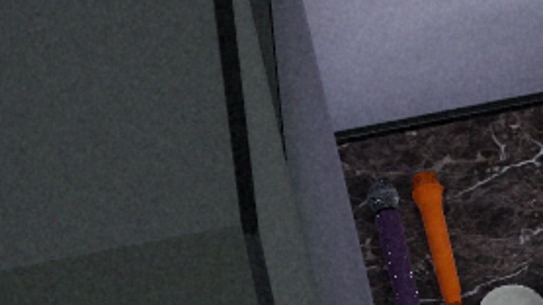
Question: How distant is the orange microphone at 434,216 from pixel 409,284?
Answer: 0.13 m.

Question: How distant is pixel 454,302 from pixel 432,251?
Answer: 0.10 m.

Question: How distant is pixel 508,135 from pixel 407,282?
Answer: 0.34 m.

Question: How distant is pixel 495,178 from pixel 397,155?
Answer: 0.16 m.

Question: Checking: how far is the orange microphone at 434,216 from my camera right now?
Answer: 4.52 m.

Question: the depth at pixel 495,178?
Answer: 4.59 m.

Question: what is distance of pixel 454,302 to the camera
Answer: 4.45 m.

